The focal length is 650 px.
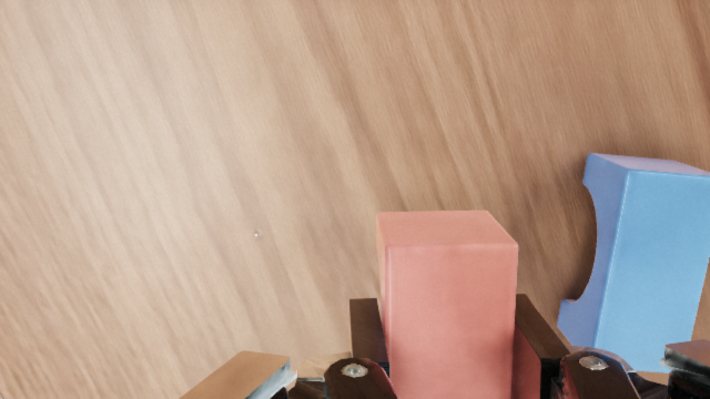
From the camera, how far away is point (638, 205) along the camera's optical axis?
179 mm

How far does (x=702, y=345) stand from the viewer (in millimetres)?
121

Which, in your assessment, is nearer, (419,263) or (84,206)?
(419,263)

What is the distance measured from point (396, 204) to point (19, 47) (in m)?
0.12

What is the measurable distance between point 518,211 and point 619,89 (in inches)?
1.93

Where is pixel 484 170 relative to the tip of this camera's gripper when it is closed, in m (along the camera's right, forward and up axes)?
(0.021, 0.039, 0.043)

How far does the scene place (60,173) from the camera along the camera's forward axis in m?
0.20

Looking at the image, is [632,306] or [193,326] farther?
[193,326]

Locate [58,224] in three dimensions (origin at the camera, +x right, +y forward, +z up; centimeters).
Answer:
(-9.5, 20.7, -0.8)

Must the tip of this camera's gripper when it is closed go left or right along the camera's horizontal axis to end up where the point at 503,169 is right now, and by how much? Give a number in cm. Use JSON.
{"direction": "right", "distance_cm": 2.7}

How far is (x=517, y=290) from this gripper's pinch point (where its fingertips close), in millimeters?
59

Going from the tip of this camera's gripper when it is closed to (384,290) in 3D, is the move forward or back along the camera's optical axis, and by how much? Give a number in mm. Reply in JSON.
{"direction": "back", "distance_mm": 23}

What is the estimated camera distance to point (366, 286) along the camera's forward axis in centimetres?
21.5

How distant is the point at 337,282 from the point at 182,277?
0.167 ft

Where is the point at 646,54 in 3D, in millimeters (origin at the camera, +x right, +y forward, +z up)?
(90, 200, 45)

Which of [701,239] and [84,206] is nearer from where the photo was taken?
[701,239]

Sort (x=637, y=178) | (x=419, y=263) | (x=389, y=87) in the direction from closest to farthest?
(x=419, y=263)
(x=637, y=178)
(x=389, y=87)

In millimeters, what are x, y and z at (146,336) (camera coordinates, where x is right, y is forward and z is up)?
(-70, 217, -46)

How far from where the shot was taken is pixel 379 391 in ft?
0.37

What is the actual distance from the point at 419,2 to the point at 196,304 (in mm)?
120

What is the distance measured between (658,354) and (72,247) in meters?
0.18

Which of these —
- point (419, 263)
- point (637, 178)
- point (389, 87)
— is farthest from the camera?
point (389, 87)

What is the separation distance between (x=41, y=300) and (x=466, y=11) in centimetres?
16.5

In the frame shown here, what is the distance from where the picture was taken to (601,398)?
0.11 m

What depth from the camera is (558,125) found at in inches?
8.03

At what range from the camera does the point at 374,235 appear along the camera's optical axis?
8.30 inches

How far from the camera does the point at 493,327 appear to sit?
0.475ft
